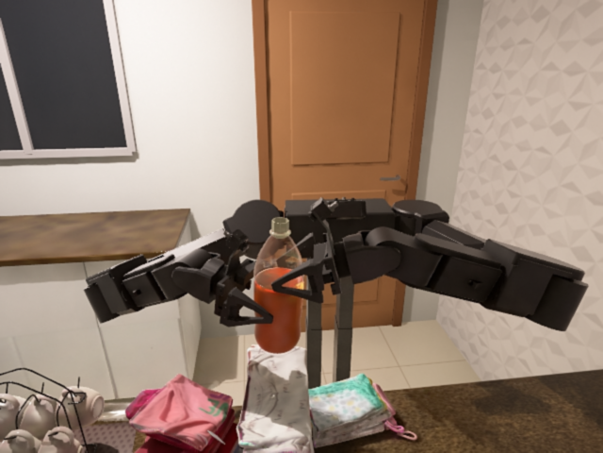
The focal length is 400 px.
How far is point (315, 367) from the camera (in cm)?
126.2
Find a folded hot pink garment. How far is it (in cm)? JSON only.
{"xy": [145, 397], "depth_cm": 67.0}
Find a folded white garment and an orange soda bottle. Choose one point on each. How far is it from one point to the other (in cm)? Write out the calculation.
Folded white garment: at (275, 413), depth ≈ 65.0 cm
Orange soda bottle: at (278, 340), depth ≈ 65.2 cm
Gap across the image ≈ 12.0 cm
Depth gap = 65.2 - 65.0 = 0.2 cm
Straight-line distance = √(gap across the image² + depth gap²) = √(12.0² + 0.2²) = 12.0 cm
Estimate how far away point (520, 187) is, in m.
1.827
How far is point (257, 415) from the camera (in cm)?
64.4
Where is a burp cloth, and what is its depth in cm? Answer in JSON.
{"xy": [347, 406], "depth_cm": 84.4}
